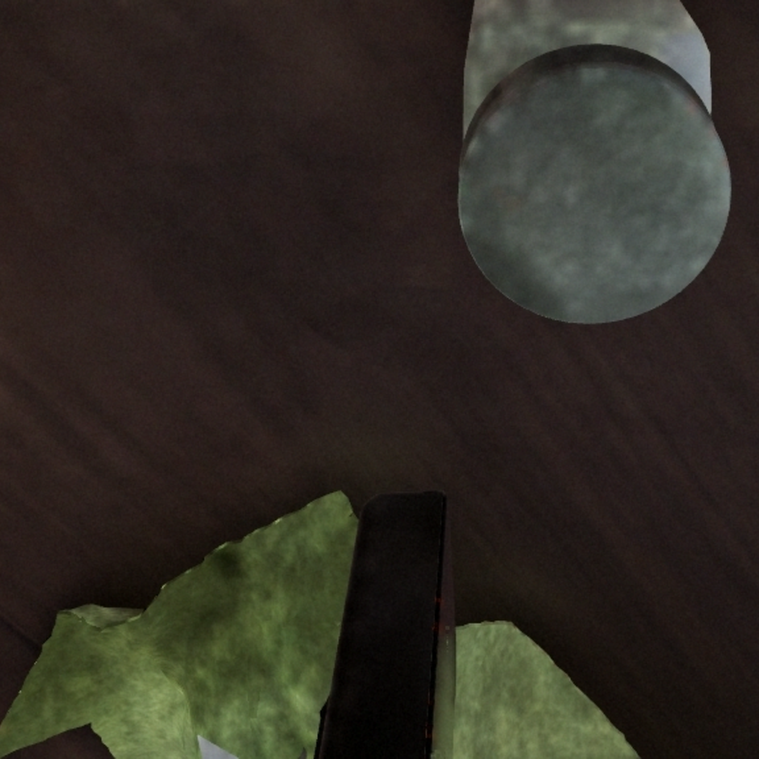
Along the gripper's forward direction, how far do the fingertips have left to the spot at pixel [29, 525]? Roughly is fine. Write numbers in words.
Nineteen centimetres
Does the spot at pixel [413, 336] lie left or right of the jaws?
Left
Does the spot at pixel [457, 301] appear on the left or right relative to the tool tip?
Left
What lateral offset do the fingertips have to make up to be aligned with the spot at pixel [29, 525]? Roughly is fine. Write numbers in words.
Sixteen centimetres left
How far does the arm still need to advance before the fingertips are even with the spot at pixel [457, 301]? Roughly is fine. Write numbers in words.
Nineteen centimetres
